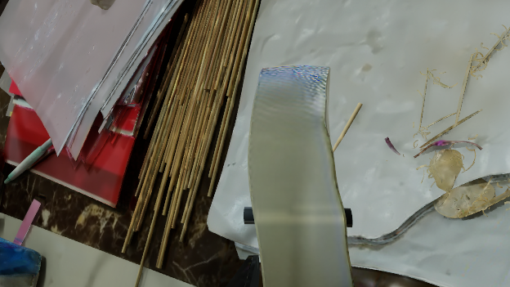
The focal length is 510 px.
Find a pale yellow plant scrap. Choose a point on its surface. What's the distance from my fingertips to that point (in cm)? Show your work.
Where the fingertips would meet: pixel (294, 261), depth ≈ 14.3 cm
Pale yellow plant scrap: pixel (445, 161), depth ≈ 33.4 cm
Ahead = object depth - fingertip depth = 33.4 - 14.3 = 19.1 cm
Right of the fingertips ≈ 9.2 cm
Down from the fingertips ≈ -4.1 cm
Total distance = √(ahead² + right² + down²) = √(19.1² + 9.2² + (-4.1)²) = 21.6 cm
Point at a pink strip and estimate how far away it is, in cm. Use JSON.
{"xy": [19, 237], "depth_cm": 60.9}
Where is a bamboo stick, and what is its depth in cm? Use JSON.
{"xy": [230, 18], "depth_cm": 47.0}
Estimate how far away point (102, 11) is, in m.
0.543
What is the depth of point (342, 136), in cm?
38.5
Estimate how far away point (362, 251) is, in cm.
36.2
